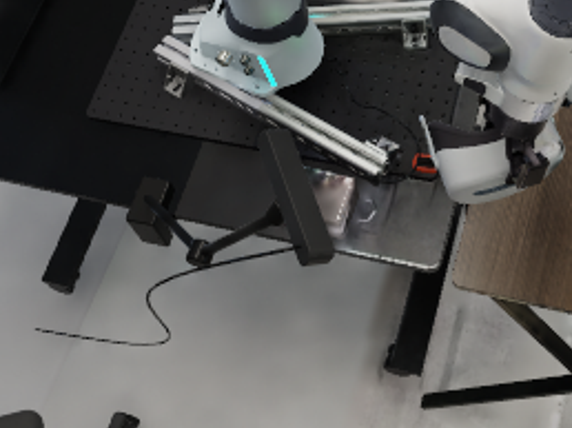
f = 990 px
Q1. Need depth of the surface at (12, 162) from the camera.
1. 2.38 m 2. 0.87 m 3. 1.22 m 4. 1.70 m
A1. 4. 1.70 m

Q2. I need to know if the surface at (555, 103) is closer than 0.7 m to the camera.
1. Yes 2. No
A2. 2. No

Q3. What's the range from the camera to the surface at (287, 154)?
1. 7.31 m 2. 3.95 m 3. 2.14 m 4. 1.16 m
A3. 4. 1.16 m

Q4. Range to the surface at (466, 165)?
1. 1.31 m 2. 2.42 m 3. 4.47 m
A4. 1. 1.31 m

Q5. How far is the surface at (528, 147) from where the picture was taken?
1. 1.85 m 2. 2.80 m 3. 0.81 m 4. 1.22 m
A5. 4. 1.22 m

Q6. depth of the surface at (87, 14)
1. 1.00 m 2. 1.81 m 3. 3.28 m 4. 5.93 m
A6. 2. 1.81 m

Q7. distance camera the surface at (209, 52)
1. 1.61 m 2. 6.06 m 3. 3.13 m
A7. 1. 1.61 m

